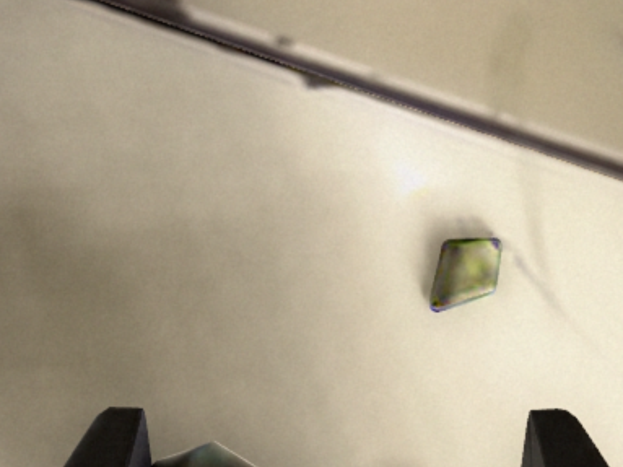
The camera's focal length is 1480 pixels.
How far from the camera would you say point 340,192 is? 6.2 inches
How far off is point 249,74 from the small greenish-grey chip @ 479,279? 1.4 inches
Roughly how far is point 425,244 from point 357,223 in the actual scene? 0.3 inches
